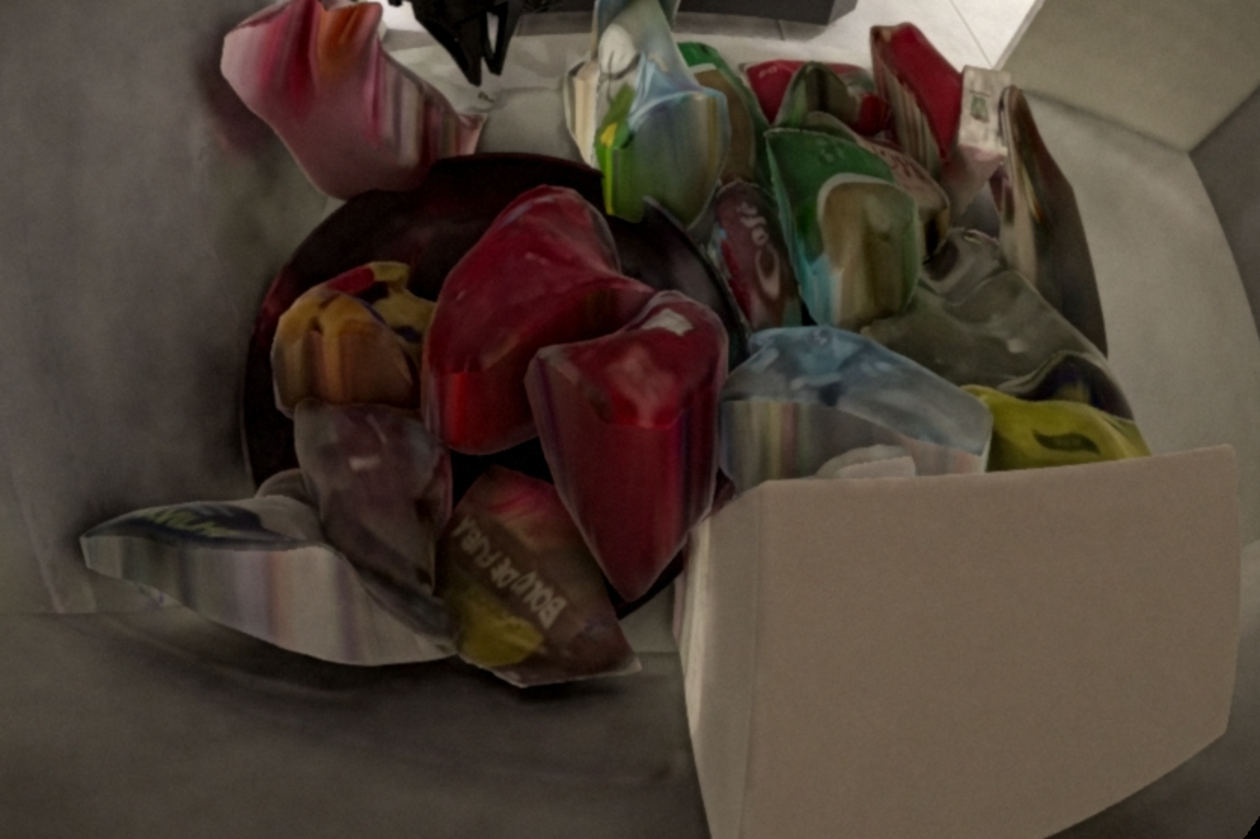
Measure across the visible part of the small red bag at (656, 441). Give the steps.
Real span ≈ 7.7 cm
Edges: (556, 489), (717, 413)
Apparent span = √((717 - 556)² + (489 - 413)²) = 178 px
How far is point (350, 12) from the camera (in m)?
0.22
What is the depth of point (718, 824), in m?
0.06
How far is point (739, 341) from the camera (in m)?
0.29
